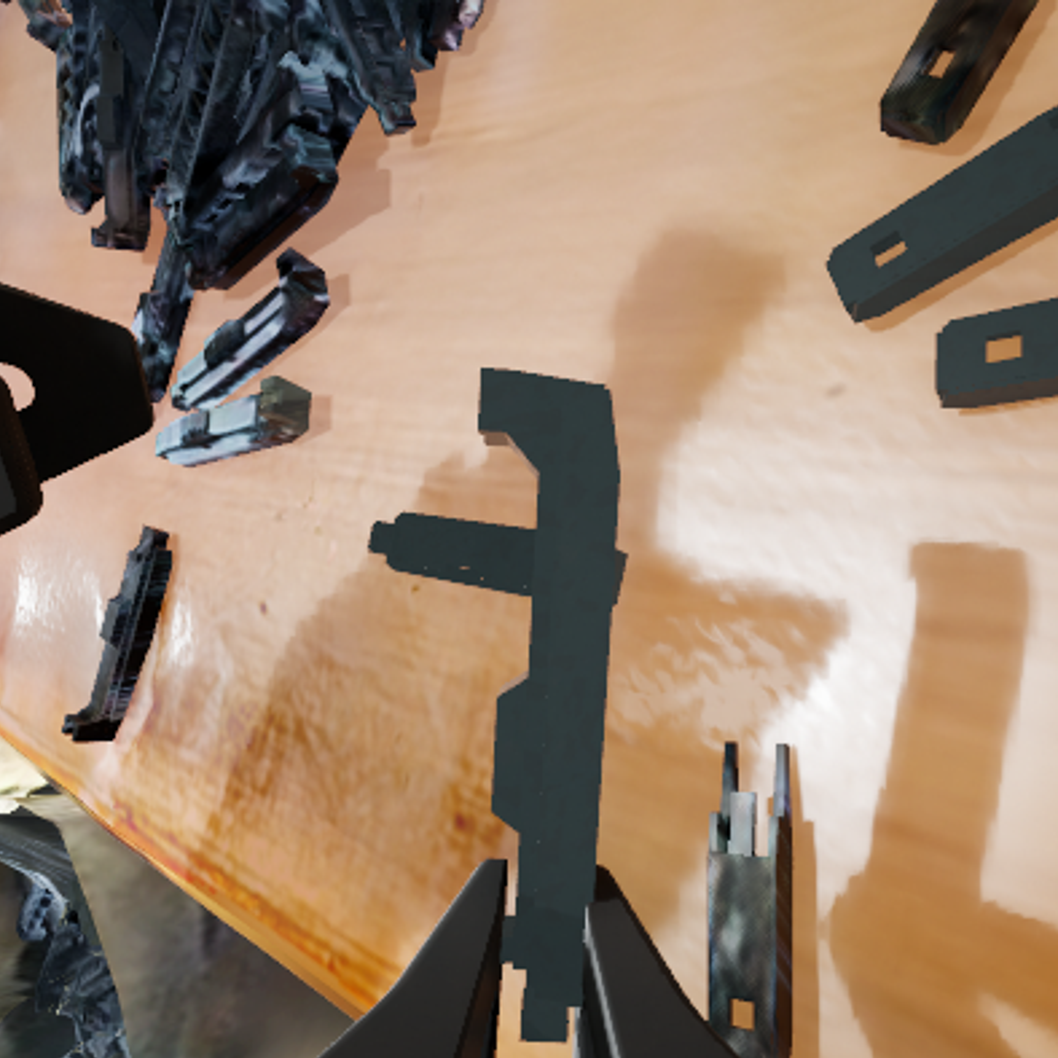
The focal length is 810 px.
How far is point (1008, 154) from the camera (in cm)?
13.2
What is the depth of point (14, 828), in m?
0.405
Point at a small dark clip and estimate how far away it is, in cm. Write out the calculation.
Position in the image: (962, 224)
Edge pixels: (994, 142), (1044, 225)
Apparent span = √((1044 - 994)² + (225 - 142)²) = 97 px
True span ≈ 1.6 cm
Distance from the camera = focal length × true span / apparent span = 810 × 1.6 / 97 = 13.4 cm
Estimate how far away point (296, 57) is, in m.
0.224
